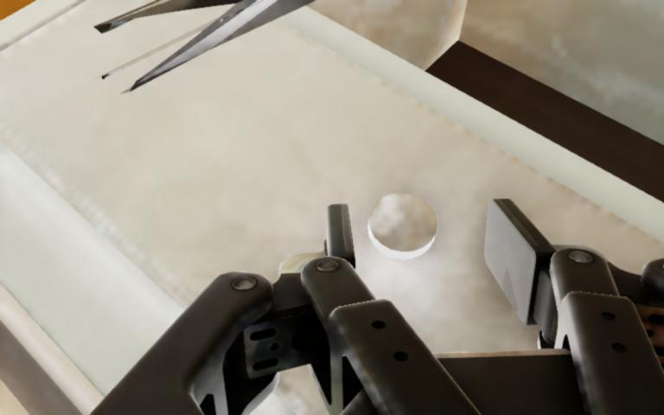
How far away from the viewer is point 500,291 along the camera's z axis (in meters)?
0.179

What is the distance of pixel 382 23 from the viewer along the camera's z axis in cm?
52.9

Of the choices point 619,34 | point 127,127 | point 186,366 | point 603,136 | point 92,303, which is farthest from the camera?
point 603,136

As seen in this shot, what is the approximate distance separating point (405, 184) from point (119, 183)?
0.353 ft

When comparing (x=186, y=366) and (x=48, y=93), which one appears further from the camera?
(x=48, y=93)

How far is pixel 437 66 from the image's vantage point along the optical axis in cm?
68.5

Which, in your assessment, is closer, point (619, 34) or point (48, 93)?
point (48, 93)

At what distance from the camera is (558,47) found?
2.028ft

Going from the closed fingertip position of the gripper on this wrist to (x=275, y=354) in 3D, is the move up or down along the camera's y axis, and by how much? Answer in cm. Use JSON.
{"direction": "down", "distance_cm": 2.6}

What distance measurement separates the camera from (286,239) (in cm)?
19.1

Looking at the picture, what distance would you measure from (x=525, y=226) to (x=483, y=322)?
4.3 cm

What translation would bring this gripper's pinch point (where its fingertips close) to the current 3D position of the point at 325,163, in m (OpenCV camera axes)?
(-0.029, -0.023, 0.038)

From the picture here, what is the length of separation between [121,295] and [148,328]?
0.017 metres

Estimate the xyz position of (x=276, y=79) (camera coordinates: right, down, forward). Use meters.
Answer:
(-0.024, -0.055, 0.233)

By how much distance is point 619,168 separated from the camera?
1.952ft

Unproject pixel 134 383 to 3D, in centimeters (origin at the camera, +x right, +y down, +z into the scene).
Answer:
(-3.2, 2.9, 8.8)

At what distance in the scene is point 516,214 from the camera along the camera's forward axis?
5.96 inches

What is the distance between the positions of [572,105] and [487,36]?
13.4cm

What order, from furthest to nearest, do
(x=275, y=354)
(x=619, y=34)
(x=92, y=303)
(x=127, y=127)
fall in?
(x=619, y=34) → (x=127, y=127) → (x=92, y=303) → (x=275, y=354)

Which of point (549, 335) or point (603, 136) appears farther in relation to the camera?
point (603, 136)

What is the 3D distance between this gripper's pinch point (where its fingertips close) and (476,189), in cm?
4.2

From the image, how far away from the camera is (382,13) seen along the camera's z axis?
51.8 cm

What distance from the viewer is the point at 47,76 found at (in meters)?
0.237

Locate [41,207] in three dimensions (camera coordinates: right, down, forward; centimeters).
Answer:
(-11.3, 0.0, 21.2)

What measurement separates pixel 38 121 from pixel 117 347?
0.343 ft

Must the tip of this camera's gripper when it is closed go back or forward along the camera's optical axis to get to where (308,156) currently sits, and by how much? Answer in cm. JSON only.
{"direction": "forward", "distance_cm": 4.0}
